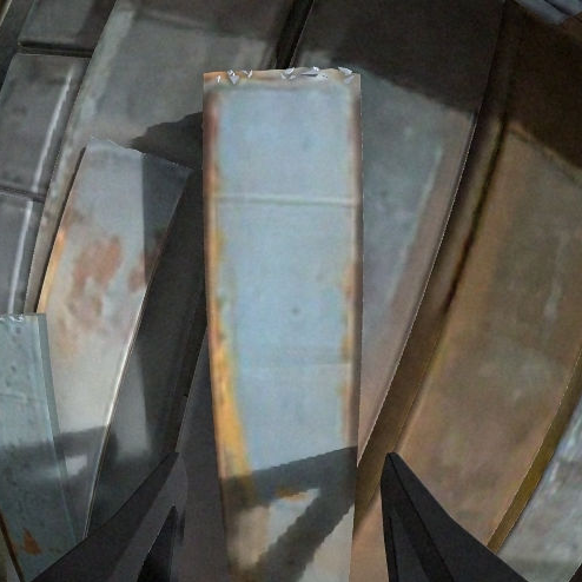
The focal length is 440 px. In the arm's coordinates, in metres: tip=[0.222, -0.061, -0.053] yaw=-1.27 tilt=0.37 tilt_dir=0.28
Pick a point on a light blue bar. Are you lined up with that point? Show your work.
Light blue bar: at (295, 444)
Where the gripper would land: (283, 457)
Error right in the image ≈ 0.003 m
Error up in the image ≈ 0.004 m
Image right, in the arm's axes = (cos(yaw), sin(yaw)) = (cos(-1.27), sin(-1.27)) = (0.296, -0.955)
Image up, in the arm's axes = (-sin(yaw), cos(yaw)) = (0.955, 0.296)
Move = error right · image right + error up · image up = 0.003 · (0.296, -0.955) + 0.004 · (0.955, 0.296) = (0.005, -0.002) m
New position = tip + move = (0.222, -0.061) + (0.005, -0.002) = (0.227, -0.063) m
Distance to move = √(0.005² + (-0.002)²) = 0.005 m
Lined up (within 0.02 m)? 0.005 < 0.02, so yes
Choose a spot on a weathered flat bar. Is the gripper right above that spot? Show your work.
Weathered flat bar: at (11, 408)
Where the gripper would land: (283, 457)
Error right in the image ≈ -0.107 m
Error up in the image ≈ 0.003 m
Image right, in the arm's axes = (cos(yaw), sin(yaw)) = (cos(-1.27), sin(-1.27)) = (0.296, -0.955)
Image up, in the arm's axes = (-sin(yaw), cos(yaw)) = (0.955, 0.296)
Move = error right · image right + error up · image up = -0.107 · (0.296, -0.955) + 0.003 · (0.955, 0.296) = (-0.029, 0.103) m
New position = tip + move = (0.222, -0.061) + (-0.029, 0.103) = (0.193, 0.042) m
Distance to move = √((-0.029)² + 0.103²) = 0.107 m
Lined up (within 0.02 m)? 0.107 ≥ 0.02, so no
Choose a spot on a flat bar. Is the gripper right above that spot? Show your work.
Flat bar: at (90, 303)
Where the gripper would land: (283, 457)
Error right in the image ≈ -0.069 m
Error up in the image ≈ 0.042 m
Image right, in the arm's axes = (cos(yaw), sin(yaw)) = (cos(-1.27), sin(-1.27)) = (0.296, -0.955)
Image up, in the arm's axes = (-sin(yaw), cos(yaw)) = (0.955, 0.296)
Move = error right · image right + error up · image up = -0.069 · (0.296, -0.955) + 0.042 · (0.955, 0.296) = (0.020, 0.078) m
New position = tip + move = (0.222, -0.061) + (0.020, 0.078) = (0.242, 0.017) m
Distance to move = √(0.020² + 0.078²) = 0.081 m
Lined up (within 0.02 m)? 0.081 ≥ 0.02, so no
